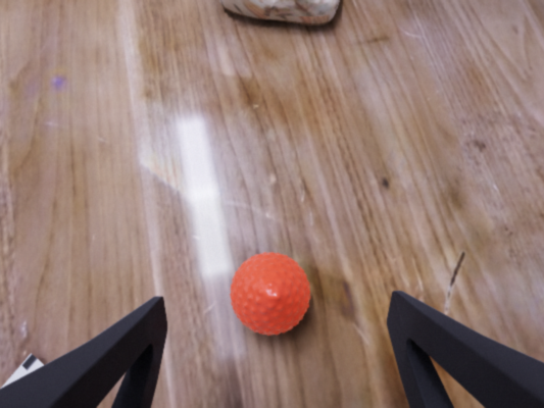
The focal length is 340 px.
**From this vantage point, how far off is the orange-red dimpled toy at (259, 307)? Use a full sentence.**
In camera coordinates, the orange-red dimpled toy at (259, 307) has a depth of 144 millimetres.

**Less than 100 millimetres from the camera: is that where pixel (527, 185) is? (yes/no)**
No

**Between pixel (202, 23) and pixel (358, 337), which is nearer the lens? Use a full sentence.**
Out of pixel (358, 337) and pixel (202, 23), closest to the camera is pixel (358, 337).

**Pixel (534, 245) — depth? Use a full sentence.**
Measured from the camera, pixel (534, 245) is 202 millimetres away.

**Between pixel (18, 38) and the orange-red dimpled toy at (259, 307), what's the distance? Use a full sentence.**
The distance of pixel (18, 38) from the orange-red dimpled toy at (259, 307) is about 249 millimetres.

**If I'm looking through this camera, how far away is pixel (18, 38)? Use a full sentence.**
Pixel (18, 38) sits 232 millimetres from the camera.

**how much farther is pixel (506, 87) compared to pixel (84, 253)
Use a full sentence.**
In this image, pixel (506, 87) is behind pixel (84, 253) by roughly 35 millimetres.

